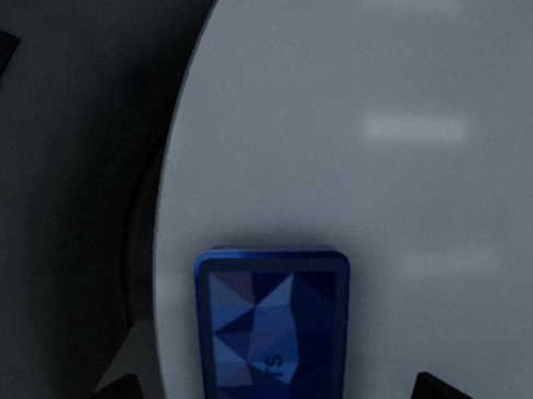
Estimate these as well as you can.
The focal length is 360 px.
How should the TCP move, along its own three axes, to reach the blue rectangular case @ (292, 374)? right: 0.5 cm; up: 0.2 cm; forward: 0.8 cm
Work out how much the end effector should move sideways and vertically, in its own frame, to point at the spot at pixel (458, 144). right: 6.9 cm; up: 7.3 cm
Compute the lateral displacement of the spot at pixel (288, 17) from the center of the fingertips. right: 0.4 cm
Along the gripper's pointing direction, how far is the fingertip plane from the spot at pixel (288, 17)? 5.3 cm
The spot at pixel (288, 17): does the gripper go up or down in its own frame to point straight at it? up
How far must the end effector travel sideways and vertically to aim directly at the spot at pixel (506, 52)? right: 9.5 cm; up: 11.5 cm
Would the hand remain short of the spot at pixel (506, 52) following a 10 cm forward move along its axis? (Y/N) N
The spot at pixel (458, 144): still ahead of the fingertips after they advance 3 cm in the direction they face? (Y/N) Y
